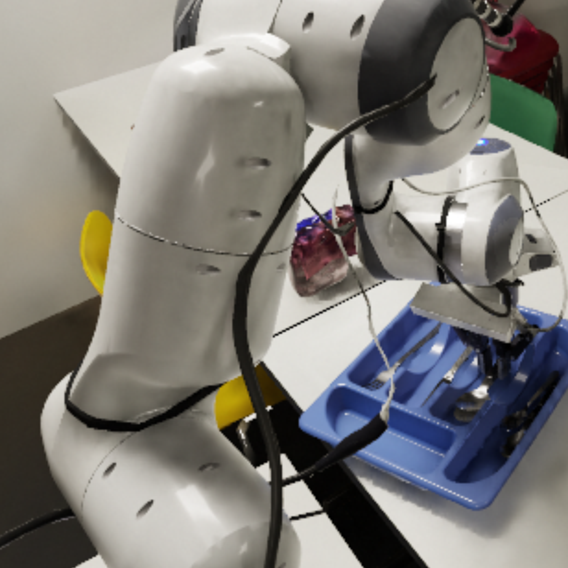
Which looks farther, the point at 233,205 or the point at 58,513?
the point at 58,513

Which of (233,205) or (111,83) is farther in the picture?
(111,83)

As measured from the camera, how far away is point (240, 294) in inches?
17.44

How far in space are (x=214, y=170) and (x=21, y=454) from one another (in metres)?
2.02

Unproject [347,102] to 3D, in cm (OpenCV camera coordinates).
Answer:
(3.8, -10.9, 45.8)

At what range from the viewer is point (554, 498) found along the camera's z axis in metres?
0.90

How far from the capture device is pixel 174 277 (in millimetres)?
441

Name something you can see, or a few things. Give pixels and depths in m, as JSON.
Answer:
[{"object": "blue cutlery tray", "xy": [441, 445], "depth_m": 0.980}]

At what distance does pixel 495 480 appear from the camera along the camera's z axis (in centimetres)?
87.9

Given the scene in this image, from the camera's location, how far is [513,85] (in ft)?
5.81

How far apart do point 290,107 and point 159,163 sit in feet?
0.26

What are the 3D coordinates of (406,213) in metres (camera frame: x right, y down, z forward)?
(0.134, -0.078, 0.830)

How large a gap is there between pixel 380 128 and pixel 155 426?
0.803 feet

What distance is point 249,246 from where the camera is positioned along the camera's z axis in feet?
1.45

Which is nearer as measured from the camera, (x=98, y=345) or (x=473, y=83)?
(x=473, y=83)

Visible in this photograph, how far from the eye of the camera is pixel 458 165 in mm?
847

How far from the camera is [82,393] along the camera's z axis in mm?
518

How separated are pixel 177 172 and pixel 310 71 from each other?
105mm
